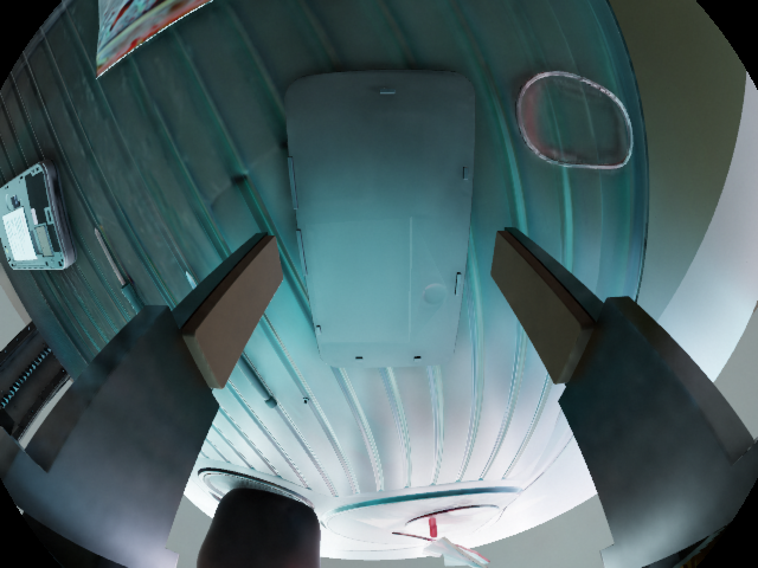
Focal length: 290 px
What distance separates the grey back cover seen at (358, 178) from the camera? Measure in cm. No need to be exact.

Seen from the camera, the grey back cover seen at (358, 178) lies at a depth of 8 centimetres.

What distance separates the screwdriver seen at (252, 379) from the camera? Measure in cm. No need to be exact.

Seen from the camera, the screwdriver seen at (252, 379) lies at a depth of 13 centimetres.

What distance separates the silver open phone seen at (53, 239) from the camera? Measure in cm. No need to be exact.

Seen from the camera, the silver open phone seen at (53, 239) lies at a depth of 8 centimetres.

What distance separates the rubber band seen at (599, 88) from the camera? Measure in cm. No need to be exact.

Seen from the camera, the rubber band seen at (599, 88) lies at a depth of 6 centimetres.

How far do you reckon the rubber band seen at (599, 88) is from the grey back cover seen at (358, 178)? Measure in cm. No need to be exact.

The grey back cover seen at (358, 178) lies at a distance from the rubber band seen at (599, 88) of about 9 centimetres.

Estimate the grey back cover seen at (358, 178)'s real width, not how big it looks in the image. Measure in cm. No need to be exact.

The grey back cover seen at (358, 178) measures 6 centimetres across.

